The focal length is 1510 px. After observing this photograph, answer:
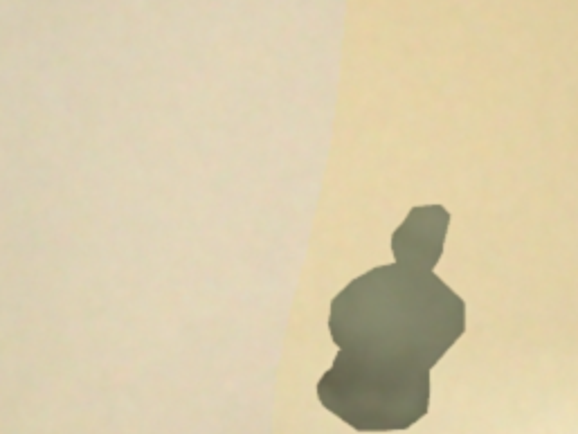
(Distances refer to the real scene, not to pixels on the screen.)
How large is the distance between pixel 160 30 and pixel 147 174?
0.055 ft

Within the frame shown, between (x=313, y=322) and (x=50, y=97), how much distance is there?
0.172ft

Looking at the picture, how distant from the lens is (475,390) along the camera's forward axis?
5.84 inches

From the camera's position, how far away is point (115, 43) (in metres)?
0.101

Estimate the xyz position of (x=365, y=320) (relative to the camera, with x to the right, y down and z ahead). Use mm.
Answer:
(7, 10, 144)

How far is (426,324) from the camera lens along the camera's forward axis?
14.2cm

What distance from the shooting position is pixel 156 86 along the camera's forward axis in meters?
0.106

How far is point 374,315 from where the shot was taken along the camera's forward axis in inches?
5.63

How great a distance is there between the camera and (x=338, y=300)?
0.142 meters

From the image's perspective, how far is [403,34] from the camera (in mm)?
104

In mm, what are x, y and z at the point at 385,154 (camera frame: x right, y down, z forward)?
(8, -5, 118)

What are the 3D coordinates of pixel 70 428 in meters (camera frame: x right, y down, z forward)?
(-0.021, 0.020, 0.145)

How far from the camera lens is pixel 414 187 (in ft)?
0.399

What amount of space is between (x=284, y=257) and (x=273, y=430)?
0.041 m

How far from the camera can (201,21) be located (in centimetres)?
10.2
